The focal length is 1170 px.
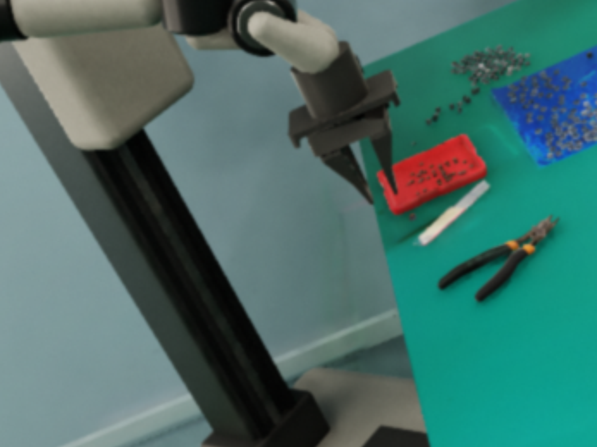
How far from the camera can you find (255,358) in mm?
1777

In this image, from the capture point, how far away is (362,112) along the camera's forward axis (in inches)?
40.54

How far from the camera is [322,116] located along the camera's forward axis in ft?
3.42

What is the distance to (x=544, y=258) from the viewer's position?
94.3 centimetres

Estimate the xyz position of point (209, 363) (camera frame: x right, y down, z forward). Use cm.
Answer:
(-13.0, 20.6, 171.8)

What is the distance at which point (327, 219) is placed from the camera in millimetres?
2019

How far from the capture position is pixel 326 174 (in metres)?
1.99

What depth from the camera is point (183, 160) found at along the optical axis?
6.449ft

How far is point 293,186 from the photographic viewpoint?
199.1 centimetres

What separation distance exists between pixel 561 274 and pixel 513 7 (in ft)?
2.21

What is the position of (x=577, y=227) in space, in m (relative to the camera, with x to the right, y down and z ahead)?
(0.232, 0.003, 0.963)

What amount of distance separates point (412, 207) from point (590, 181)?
0.596ft

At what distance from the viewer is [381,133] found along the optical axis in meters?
1.04

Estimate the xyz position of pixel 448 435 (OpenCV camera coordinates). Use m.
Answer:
(0.104, 0.147, 0.796)
